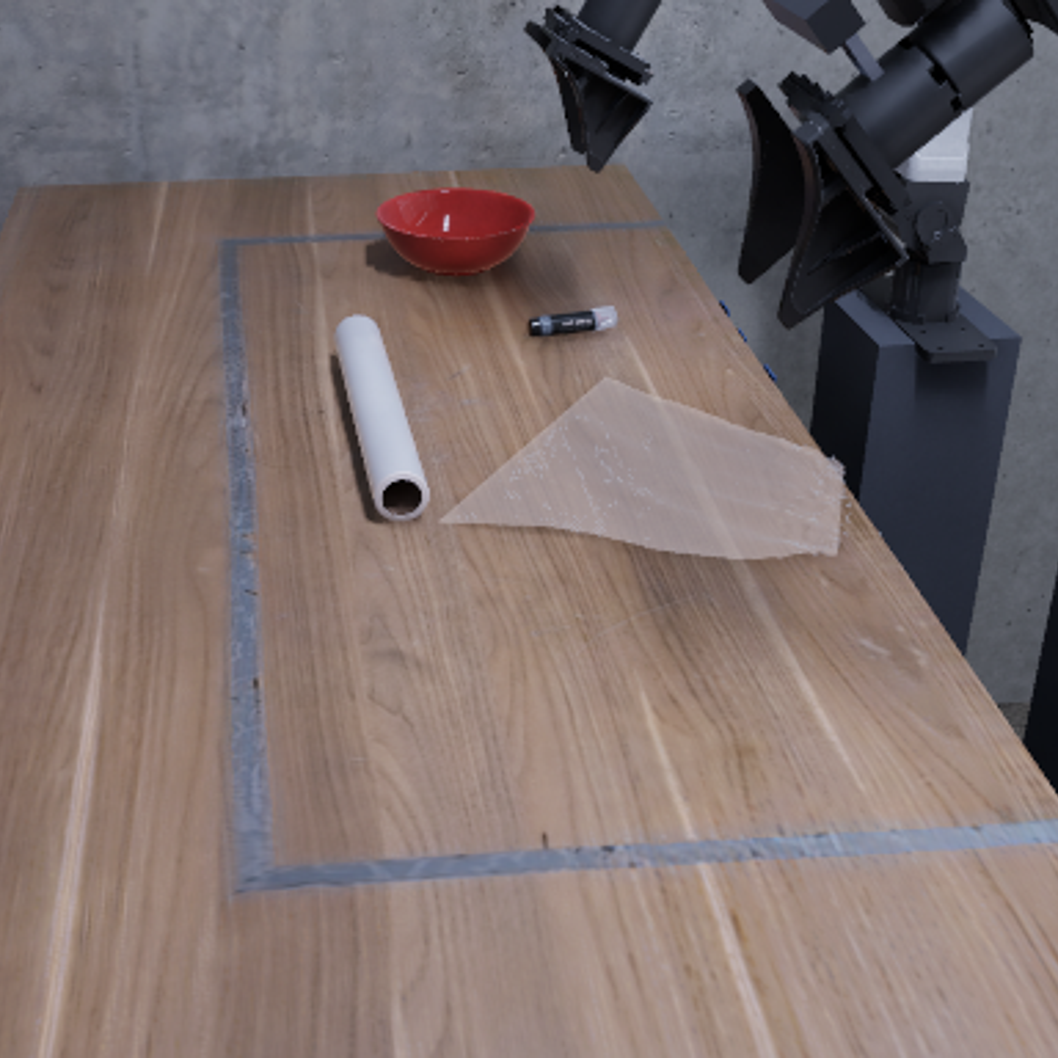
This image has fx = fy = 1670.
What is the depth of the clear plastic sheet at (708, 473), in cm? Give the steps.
Actual size ≈ 25.4 cm
Opposite edges: (521, 449), (842, 491)
Size in pixels = √((842 - 521)² + (491 - 449)²) = 324 px
Distance = focal length · actual size / size in pixels = 1670 · 25.4 / 324 = 130.9 cm
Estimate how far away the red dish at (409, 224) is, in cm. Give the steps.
Actual size ≈ 13.9 cm
Opposite edges: (386, 231), (525, 231)
Size in pixels = 525 - 386 = 139 px
Distance = focal length · actual size / size in pixels = 1670 · 13.9 / 139 = 167.0 cm
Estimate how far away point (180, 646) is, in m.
1.098
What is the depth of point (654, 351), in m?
1.531
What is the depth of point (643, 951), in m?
0.848
